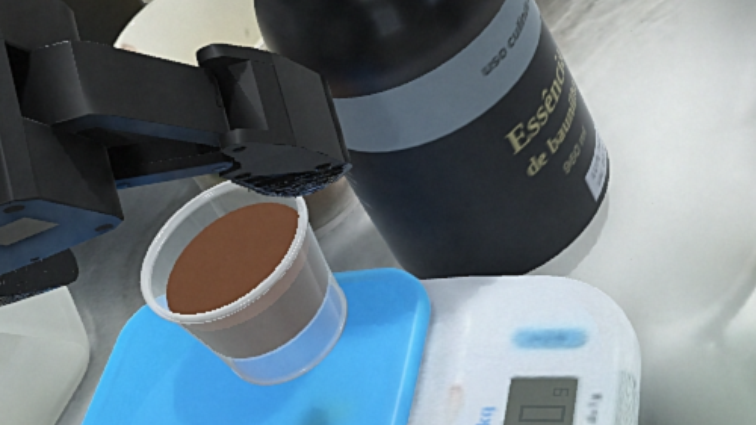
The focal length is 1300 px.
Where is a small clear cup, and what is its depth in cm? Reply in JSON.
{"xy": [223, 283], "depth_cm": 45.6}
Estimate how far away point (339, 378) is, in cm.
45.7
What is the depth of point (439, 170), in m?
0.452
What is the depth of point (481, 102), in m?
0.439
